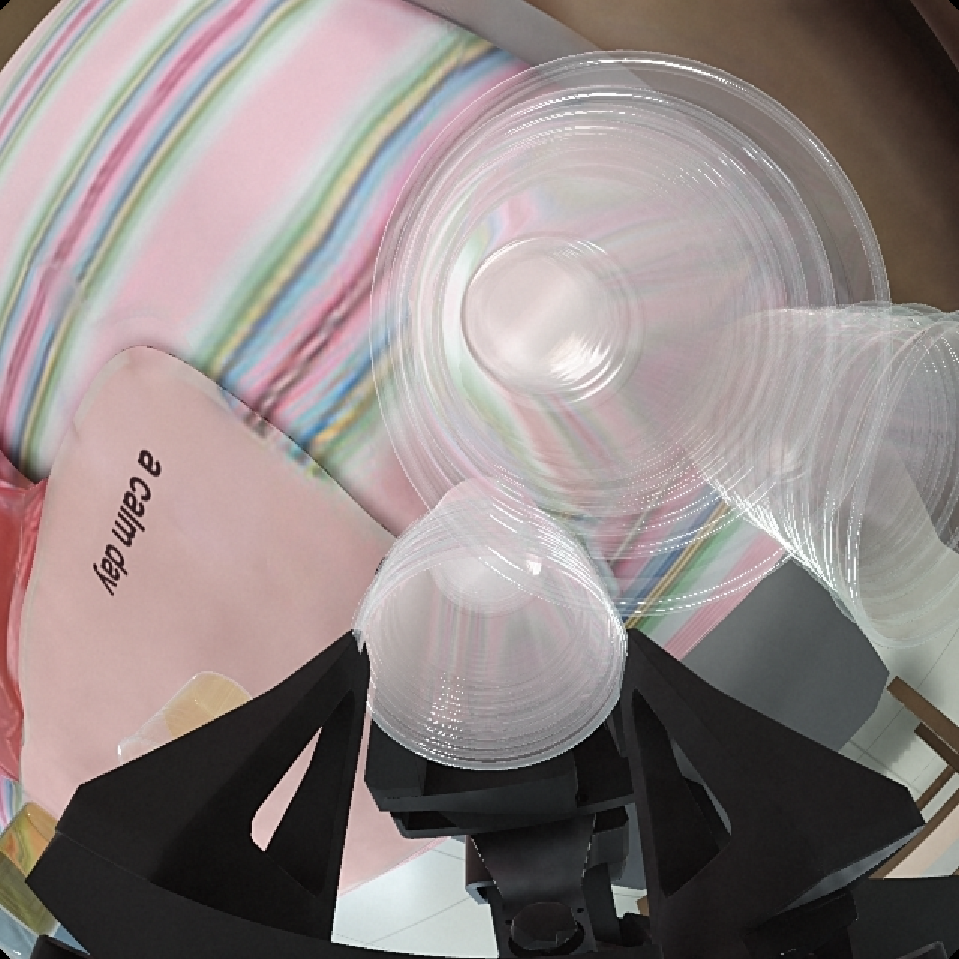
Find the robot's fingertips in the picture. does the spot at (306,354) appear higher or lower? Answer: higher
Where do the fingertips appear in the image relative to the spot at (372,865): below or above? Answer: above
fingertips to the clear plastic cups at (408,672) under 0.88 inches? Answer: no
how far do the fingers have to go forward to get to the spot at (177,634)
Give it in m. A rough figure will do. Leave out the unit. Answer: 0.08
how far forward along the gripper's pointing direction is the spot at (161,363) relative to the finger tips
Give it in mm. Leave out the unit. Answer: 103
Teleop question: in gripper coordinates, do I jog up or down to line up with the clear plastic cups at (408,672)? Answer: down
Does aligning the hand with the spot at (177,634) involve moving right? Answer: no
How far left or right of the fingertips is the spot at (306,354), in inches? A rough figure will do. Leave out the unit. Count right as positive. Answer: -3
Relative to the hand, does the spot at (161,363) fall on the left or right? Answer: left
